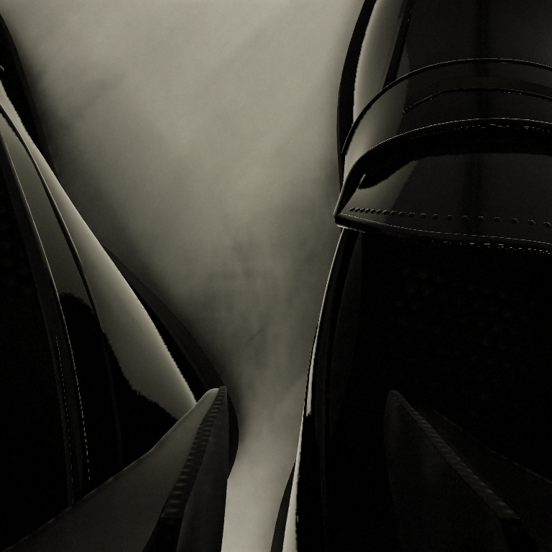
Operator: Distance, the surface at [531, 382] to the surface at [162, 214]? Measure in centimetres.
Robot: 13.5 cm.
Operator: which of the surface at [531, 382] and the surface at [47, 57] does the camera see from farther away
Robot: The surface at [47, 57].
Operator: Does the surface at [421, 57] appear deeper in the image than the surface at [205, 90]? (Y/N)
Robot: N.
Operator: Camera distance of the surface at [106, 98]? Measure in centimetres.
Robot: 21.1 cm.
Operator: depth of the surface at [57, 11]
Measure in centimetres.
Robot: 21.7 cm.
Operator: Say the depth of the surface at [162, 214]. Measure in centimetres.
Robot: 20.5 cm.
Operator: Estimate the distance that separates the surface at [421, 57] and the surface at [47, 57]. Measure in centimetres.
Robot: 14.1 cm.
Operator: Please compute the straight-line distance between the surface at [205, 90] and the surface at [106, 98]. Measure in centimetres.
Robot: 3.7 cm.
